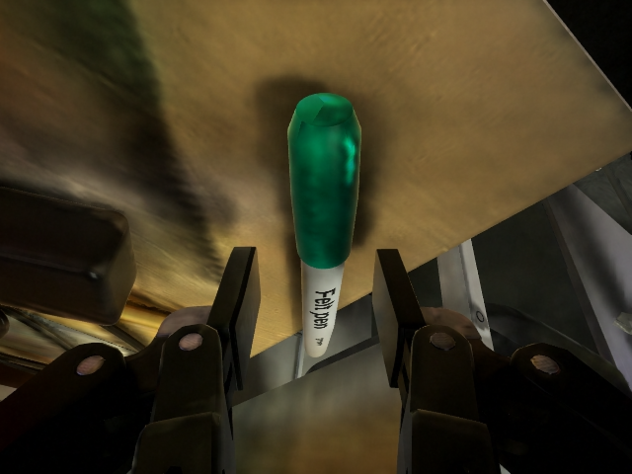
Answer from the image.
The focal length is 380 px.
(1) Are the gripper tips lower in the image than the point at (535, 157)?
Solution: Yes.
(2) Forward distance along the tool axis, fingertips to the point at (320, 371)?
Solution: About 11.4 centimeters along the axis.
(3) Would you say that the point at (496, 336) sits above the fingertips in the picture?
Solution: No.
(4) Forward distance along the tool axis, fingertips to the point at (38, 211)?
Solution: About 0.9 centimeters along the axis.
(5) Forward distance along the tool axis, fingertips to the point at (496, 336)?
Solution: About 6.8 centimeters along the axis.
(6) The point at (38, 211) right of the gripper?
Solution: No.
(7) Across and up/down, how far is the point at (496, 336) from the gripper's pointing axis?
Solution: Shift 10.9 centimeters to the right and 9.1 centimeters down.
